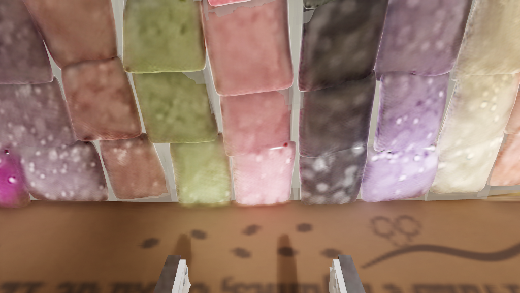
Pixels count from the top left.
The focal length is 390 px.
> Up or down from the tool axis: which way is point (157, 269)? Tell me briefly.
Move the gripper down.
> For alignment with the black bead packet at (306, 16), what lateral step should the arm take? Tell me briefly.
23 millimetres right, roughly.
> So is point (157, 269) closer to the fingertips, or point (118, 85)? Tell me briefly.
Point (157, 269) — that one's closer.
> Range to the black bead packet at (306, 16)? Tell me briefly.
The black bead packet at (306, 16) sits about 189 millimetres away.
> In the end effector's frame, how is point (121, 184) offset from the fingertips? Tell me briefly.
Move 88 millimetres left, 34 millimetres down and 108 millimetres forward.
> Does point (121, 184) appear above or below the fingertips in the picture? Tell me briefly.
Point (121, 184) appears above the fingertips in the picture.
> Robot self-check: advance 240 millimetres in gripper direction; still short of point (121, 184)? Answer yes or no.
no
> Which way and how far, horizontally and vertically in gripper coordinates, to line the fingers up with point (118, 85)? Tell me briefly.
Shift 74 millimetres left and 37 millimetres up.
